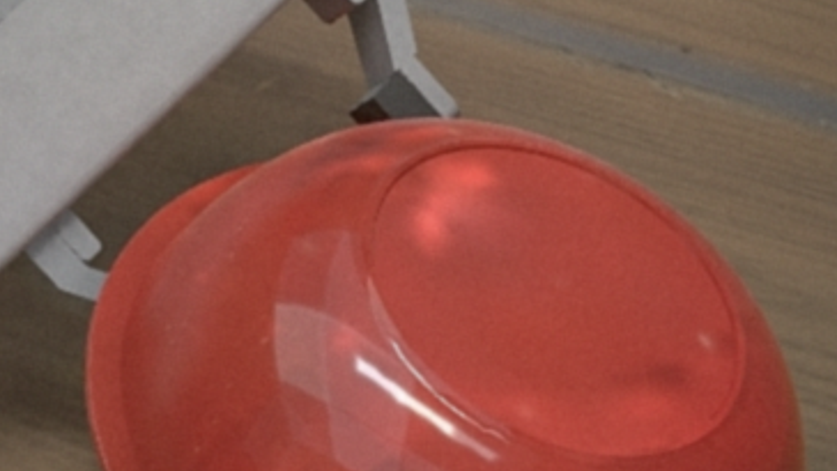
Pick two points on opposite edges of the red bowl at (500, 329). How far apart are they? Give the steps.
Actual size ≈ 14.5 cm
Opposite edges: (89, 427), (801, 427)
Size in pixels = 801 - 89 = 712 px
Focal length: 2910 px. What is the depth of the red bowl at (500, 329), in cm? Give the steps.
Depth = focal length · actual size / size in pixels = 2910 · 14.5 / 712 = 59.3 cm
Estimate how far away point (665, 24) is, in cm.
82.9
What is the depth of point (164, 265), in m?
0.609
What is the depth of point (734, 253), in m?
0.737
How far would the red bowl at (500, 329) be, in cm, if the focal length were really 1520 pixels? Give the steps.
Depth = focal length · actual size / size in pixels = 1520 · 14.5 / 712 = 31.0 cm
